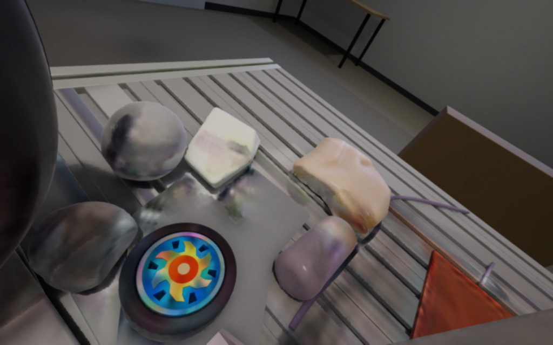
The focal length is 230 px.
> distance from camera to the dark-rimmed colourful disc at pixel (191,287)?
142 mm
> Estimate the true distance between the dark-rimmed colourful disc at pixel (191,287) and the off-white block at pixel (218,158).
117 mm
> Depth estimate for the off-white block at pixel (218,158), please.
223 mm
